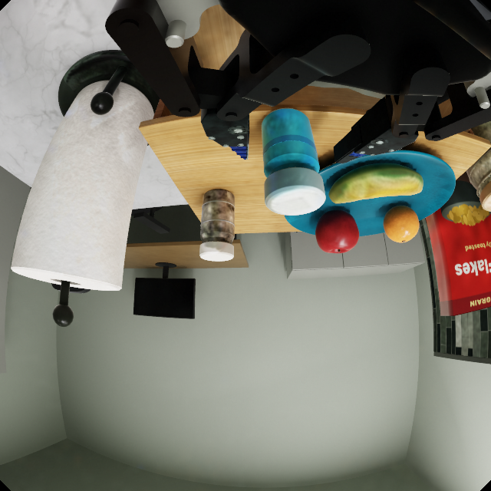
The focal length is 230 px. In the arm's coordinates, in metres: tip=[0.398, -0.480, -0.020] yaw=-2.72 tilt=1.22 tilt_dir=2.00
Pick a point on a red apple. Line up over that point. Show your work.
Red apple: pixel (341, 235)
Spot straight below the gripper: (285, 119)
Error right in the picture ≈ 0.105 m
Error up in the picture ≈ -0.155 m
Picture right, in the arm's axes = (cos(yaw), sin(yaw)) = (cos(-2.72), sin(-2.72)) = (-0.912, -0.409)
Picture up, in the arm's axes = (-sin(yaw), cos(yaw)) = (0.409, -0.912)
Move = error right · picture right + error up · picture up = 0.105 · (-0.912, -0.409) + (-0.155) · (0.409, -0.912) = (-0.159, 0.098) m
New position = tip + move = (0.398, -0.480) + (-0.159, 0.098) = (0.239, -0.382) m
Length of the move = √((-0.159)² + 0.098²) = 0.187 m
Already lined up (within 0.02 m)? 0.187 ≥ 0.02, so no
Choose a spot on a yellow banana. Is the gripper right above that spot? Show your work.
Yellow banana: pixel (357, 184)
Spot straight below the gripper: (285, 119)
Error right in the picture ≈ 0.083 m
Error up in the picture ≈ -0.050 m
Picture right, in the arm's axes = (cos(yaw), sin(yaw)) = (cos(-2.72), sin(-2.72)) = (-0.912, -0.409)
Picture up, in the arm's axes = (-sin(yaw), cos(yaw)) = (0.409, -0.912)
Move = error right · picture right + error up · picture up = 0.083 · (-0.912, -0.409) + (-0.050) · (0.409, -0.912) = (-0.096, 0.012) m
New position = tip + move = (0.398, -0.480) + (-0.096, 0.012) = (0.302, -0.468) m
Length of the move = √((-0.096)² + 0.012²) = 0.097 m
Lined up (within 0.02 m)? 0.097 ≥ 0.02, so no
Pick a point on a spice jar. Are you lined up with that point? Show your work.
Spice jar: pixel (224, 215)
Spot straight below the gripper: (285, 119)
Error right in the picture ≈ -0.060 m
Error up in the picture ≈ -0.121 m
Picture right, in the arm's axes = (cos(yaw), sin(yaw)) = (cos(-2.72), sin(-2.72)) = (-0.912, -0.409)
Picture up, in the arm's axes = (-sin(yaw), cos(yaw)) = (0.409, -0.912)
Move = error right · picture right + error up · picture up = -0.060 · (-0.912, -0.409) + (-0.121) · (0.409, -0.912) = (0.005, 0.135) m
New position = tip + move = (0.398, -0.480) + (0.005, 0.135) = (0.403, -0.345) m
Length of the move = √(0.005² + 0.135²) = 0.135 m
Lined up (within 0.02 m)? 0.135 ≥ 0.02, so no
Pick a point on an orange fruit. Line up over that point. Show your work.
Orange fruit: pixel (406, 225)
Spot straight below the gripper: (285, 119)
Error right in the picture ≈ 0.207 m
Error up in the picture ≈ -0.126 m
Picture right, in the arm's axes = (cos(yaw), sin(yaw)) = (cos(-2.72), sin(-2.72)) = (-0.912, -0.409)
Picture up, in the arm's axes = (-sin(yaw), cos(yaw)) = (0.409, -0.912)
Move = error right · picture right + error up · picture up = 0.207 · (-0.912, -0.409) + (-0.126) · (0.409, -0.912) = (-0.240, 0.030) m
New position = tip + move = (0.398, -0.480) + (-0.240, 0.030) = (0.158, -0.450) m
Length of the move = √((-0.240)² + 0.030²) = 0.242 m
Already lined up (within 0.02 m)? 0.242 ≥ 0.02, so no
